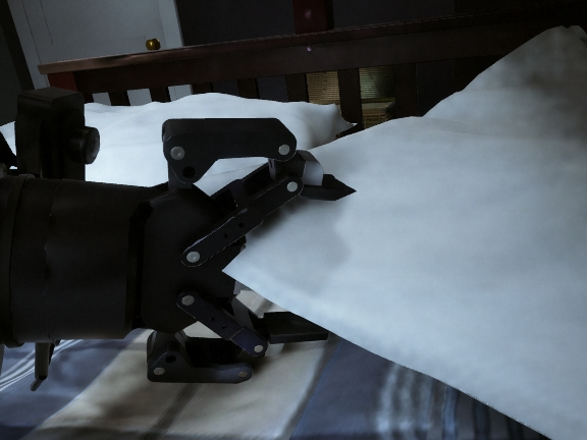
What's the camera's distance to the spot at pixel (307, 60)?
Options: 0.427 m | 0.810 m | 0.225 m
0.810 m

does the spot at pixel (579, 112) sit further than 0.7 m away from the lens
Options: Yes | No
No

Tell me the distance from the viewpoint to the spot at pixel (93, 305).
Options: 0.192 m | 0.381 m | 0.097 m
0.192 m

Distance between the spot at pixel (536, 129) and the spot at pixel (58, 436) please
Options: 0.344 m | 0.231 m | 0.155 m | 0.512 m
0.344 m

What is the distance between the camera and the spot at pixel (52, 231)?
Options: 0.057 m | 0.031 m | 0.103 m | 0.187 m
0.187 m

